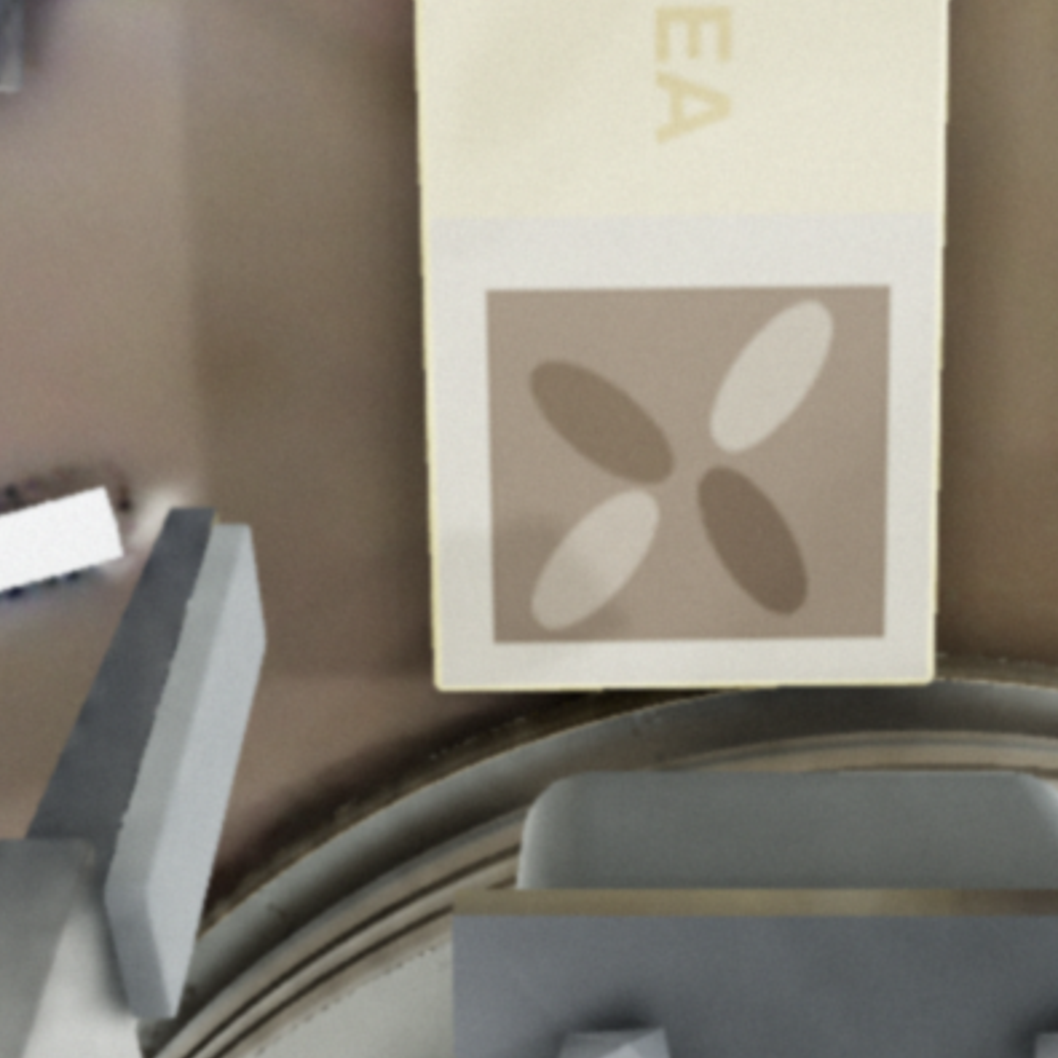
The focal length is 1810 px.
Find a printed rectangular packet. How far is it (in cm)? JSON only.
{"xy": [590, 520], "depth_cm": 20.3}
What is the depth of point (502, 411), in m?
0.201
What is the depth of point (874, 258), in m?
0.198
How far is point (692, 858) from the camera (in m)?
0.069
